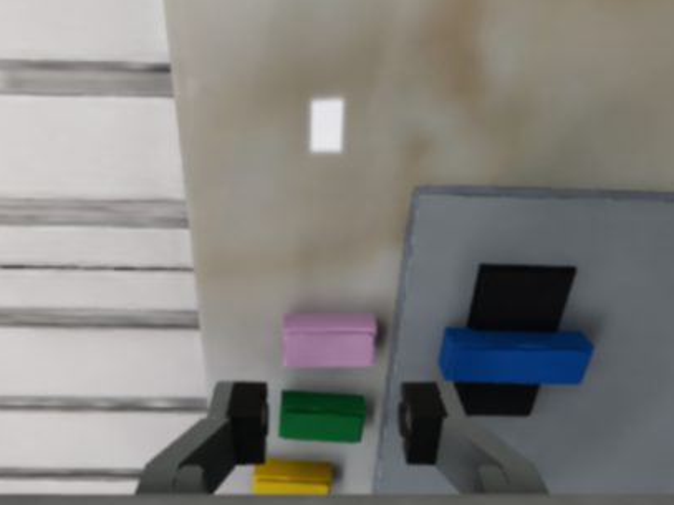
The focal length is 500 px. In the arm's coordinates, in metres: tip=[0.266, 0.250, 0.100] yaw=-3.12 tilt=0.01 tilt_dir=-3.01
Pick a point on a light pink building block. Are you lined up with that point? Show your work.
Light pink building block: at (350, 331)
Spot straight below the gripper: (330, 354)
Gap right in the picture ≈ 0.006 m
Gap up in the picture ≈ 0.008 m
Picture right, in the arm's axes = (cos(yaw), sin(yaw)) = (cos(-3.12), sin(-3.12)) = (-1.000, -0.022)
Picture up, in the arm's axes = (-sin(yaw), cos(yaw)) = (0.022, -1.000)
Move = gap right × picture right + gap up × picture up = 0.006 × (-1.000, -0.022) + 0.008 × (0.022, -1.000) = (-0.006, -0.008) m
Goal = tip + move = (0.266, 0.250) + (-0.006, -0.008) = (0.260, 0.242) m
Distance to move = √((-0.006)² + (-0.008)²) = 0.010 m
Lined up (within 0.02 m)? 0.010 < 0.02, so yes
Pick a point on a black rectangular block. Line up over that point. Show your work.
Black rectangular block: at (494, 290)
Spot straight below the gripper: (330, 354)
Gap right in the picture ≈ 0.054 m
Gap up in the picture ≈ 0.022 m
Picture right, in the arm's axes = (cos(yaw), sin(yaw)) = (cos(-3.12), sin(-3.12)) = (-1.000, -0.022)
Picture up, in the arm's axes = (-sin(yaw), cos(yaw)) = (0.022, -1.000)
Move = gap right × picture right + gap up × picture up = 0.054 × (-1.000, -0.022) + 0.022 × (0.022, -1.000) = (-0.054, -0.023) m
Goal = tip + move = (0.266, 0.250) + (-0.054, -0.023) = (0.212, 0.227) m
Distance to move = √((-0.054)² + (-0.023)²) = 0.059 m
Already lined up (within 0.02 m)? 0.059 ≥ 0.02, so no
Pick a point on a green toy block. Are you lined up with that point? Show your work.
Green toy block: at (300, 421)
Spot straight below the gripper: (330, 354)
Gap right in the picture ≈ -0.011 m
Gap up in the picture ≈ -0.031 m
Picture right, in the arm's axes = (cos(yaw), sin(yaw)) = (cos(-3.12), sin(-3.12)) = (-1.000, -0.022)
Picture up, in the arm's axes = (-sin(yaw), cos(yaw)) = (0.022, -1.000)
Move = gap right × picture right + gap up × picture up = -0.011 × (-1.000, -0.022) + (-0.031) × (0.022, -1.000) = (0.010, 0.031) m
Goal = tip + move = (0.266, 0.250) + (0.010, 0.031) = (0.276, 0.281) m
Distance to move = √(0.010² + 0.031²) = 0.033 m
Lined up (within 0.02 m)? 0.033 ≥ 0.02, so no
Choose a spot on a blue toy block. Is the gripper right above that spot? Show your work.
Blue toy block: at (495, 353)
Spot straight below the gripper: (330, 354)
Gap right in the picture ≈ 0.055 m
Gap up in the picture ≈ 0.004 m
Picture right, in the arm's axes = (cos(yaw), sin(yaw)) = (cos(-3.12), sin(-3.12)) = (-1.000, -0.022)
Picture up, in the arm's axes = (-sin(yaw), cos(yaw)) = (0.022, -1.000)
Move = gap right × picture right + gap up × picture up = 0.055 × (-1.000, -0.022) + 0.004 × (0.022, -1.000) = (-0.055, -0.005) m
Goal = tip + move = (0.266, 0.250) + (-0.055, -0.005) = (0.211, 0.245) m
Distance to move = √((-0.055)² + (-0.005)²) = 0.055 m
Lined up (within 0.02 m)? 0.055 ≥ 0.02, so no
